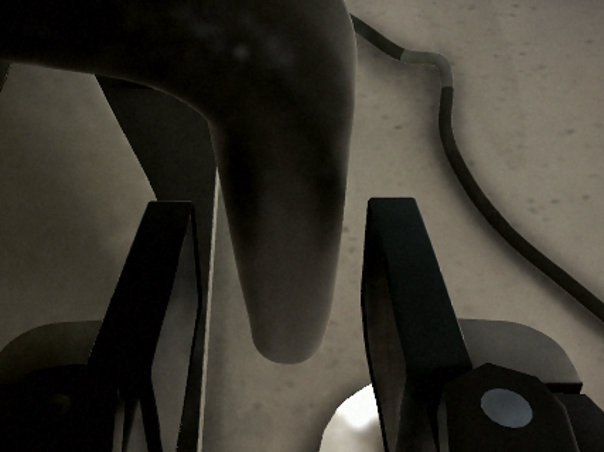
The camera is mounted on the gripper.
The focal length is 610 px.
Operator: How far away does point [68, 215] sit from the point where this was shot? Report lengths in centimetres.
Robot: 9.9 centimeters
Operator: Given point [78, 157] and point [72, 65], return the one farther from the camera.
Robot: point [78, 157]
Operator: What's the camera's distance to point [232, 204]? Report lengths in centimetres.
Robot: 8.5 centimeters
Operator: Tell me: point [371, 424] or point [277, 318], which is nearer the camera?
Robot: point [277, 318]
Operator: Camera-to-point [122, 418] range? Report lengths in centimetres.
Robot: 5.9 centimeters
